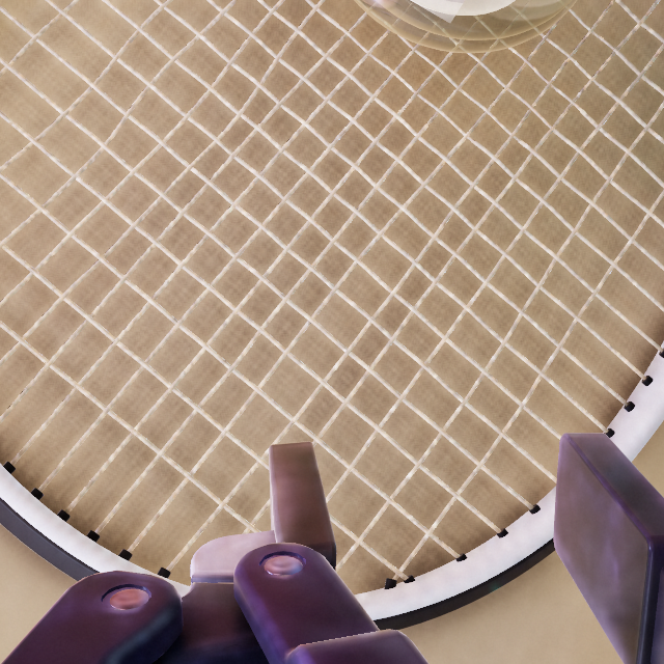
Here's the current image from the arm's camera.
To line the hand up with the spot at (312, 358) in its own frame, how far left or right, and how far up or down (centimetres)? left by 0.6 cm / down by 3.2 cm
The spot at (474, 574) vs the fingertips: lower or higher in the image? lower
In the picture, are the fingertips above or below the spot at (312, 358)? below
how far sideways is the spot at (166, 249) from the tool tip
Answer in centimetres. left by 5.3 cm
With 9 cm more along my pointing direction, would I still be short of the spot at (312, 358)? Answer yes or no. yes
